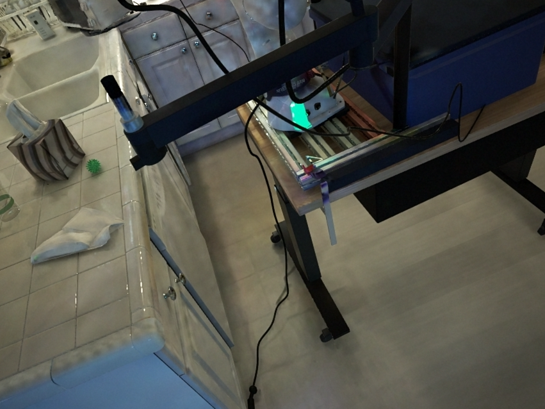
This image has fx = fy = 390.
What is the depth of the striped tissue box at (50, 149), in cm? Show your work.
Physical size ≈ 16.1 cm
Endpoints: (27, 170), (70, 132)
Size in pixels = √((70 − 27)² + (170 − 132)²) = 57 px
Depth = focal length × physical size / size in pixels = 390 × 16.1 / 57 = 110.2 cm
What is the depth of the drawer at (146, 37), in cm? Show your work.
Physical size ≈ 29.8 cm
Endpoints: (127, 45), (181, 24)
Size in pixels = √((181 − 127)² + (45 − 24)²) = 58 px
Depth = focal length × physical size / size in pixels = 390 × 29.8 / 58 = 200.4 cm
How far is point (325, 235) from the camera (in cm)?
191.3
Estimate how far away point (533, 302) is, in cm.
148.1
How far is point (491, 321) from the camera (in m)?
1.470
